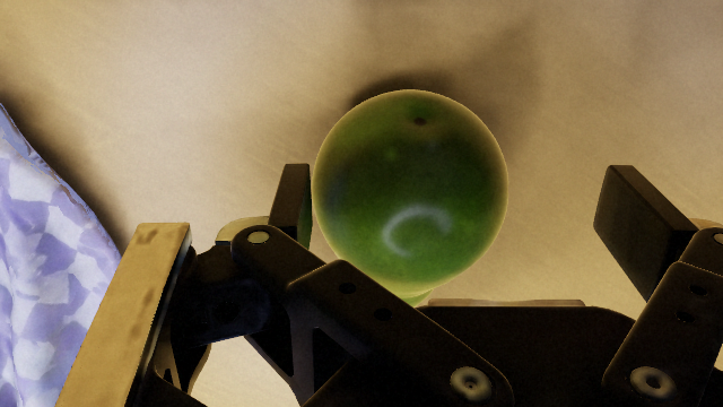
Which lies at the greater depth: the point at (9, 18) or the point at (107, 219)?
Options: the point at (9, 18) | the point at (107, 219)
Answer: the point at (107, 219)
Which one's nearer, the point at (539, 78) or the point at (420, 257)?
Options: the point at (539, 78) | the point at (420, 257)
Answer: the point at (420, 257)
Under 120 mm from the camera, the point at (22, 293)?
Options: No | Yes
Answer: No
What distance separates the point at (26, 2) from the camera?
Options: 189 mm | 91 mm | 391 mm | 808 mm
Answer: 189 mm
Calculate the distance from the point at (539, 78) to the point at (107, 219).
Options: 371 mm | 46 mm | 185 mm | 92 mm
Answer: 185 mm
Determine the distance from the point at (420, 257) to the point at (22, 293).
Options: 225 mm | 155 mm | 474 mm | 327 mm
Answer: 155 mm
